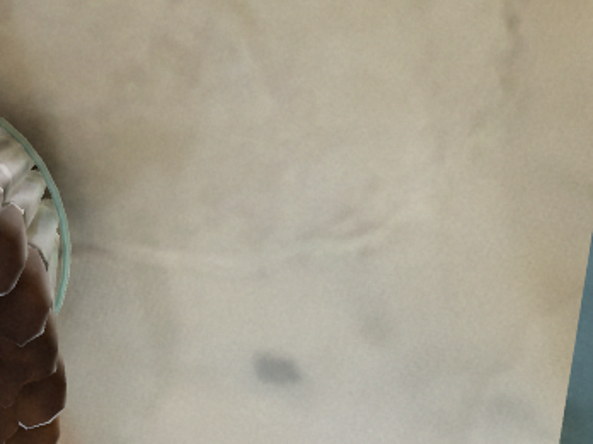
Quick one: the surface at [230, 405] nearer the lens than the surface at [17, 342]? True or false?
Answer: False
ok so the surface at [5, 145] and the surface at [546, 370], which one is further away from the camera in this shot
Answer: surface at [546, 370]
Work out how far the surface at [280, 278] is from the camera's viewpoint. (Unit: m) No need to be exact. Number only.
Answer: 0.18
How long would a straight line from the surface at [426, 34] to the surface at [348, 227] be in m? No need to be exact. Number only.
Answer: 0.04
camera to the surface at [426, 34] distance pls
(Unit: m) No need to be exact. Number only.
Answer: 0.17
